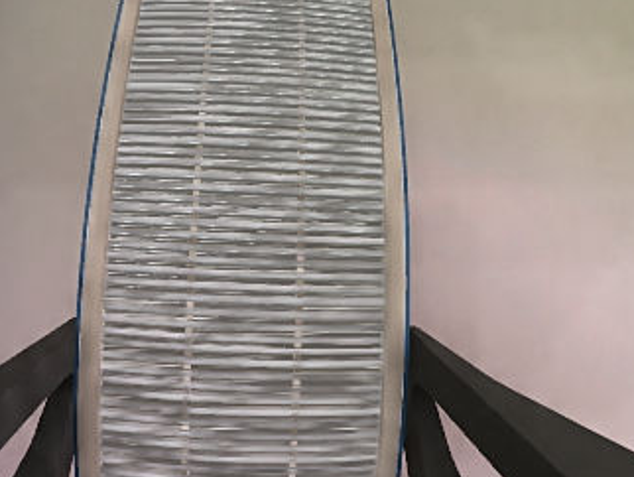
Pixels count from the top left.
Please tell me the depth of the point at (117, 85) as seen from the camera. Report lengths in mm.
106 mm
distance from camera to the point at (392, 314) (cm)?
11.0 cm
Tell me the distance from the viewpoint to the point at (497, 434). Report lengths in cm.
7.0 cm
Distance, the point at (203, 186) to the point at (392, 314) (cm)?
5.6 cm
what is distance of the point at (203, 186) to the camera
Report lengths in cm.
10.7 cm
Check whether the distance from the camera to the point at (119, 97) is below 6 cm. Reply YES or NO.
NO
